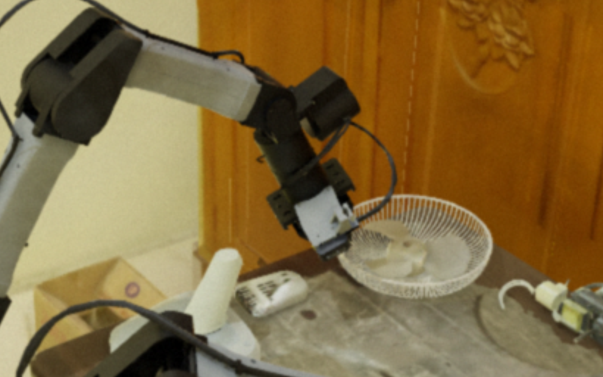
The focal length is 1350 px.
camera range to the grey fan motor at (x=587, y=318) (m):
1.65
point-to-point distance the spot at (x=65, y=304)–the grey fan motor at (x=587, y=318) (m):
1.04
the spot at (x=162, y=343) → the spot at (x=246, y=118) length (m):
0.62
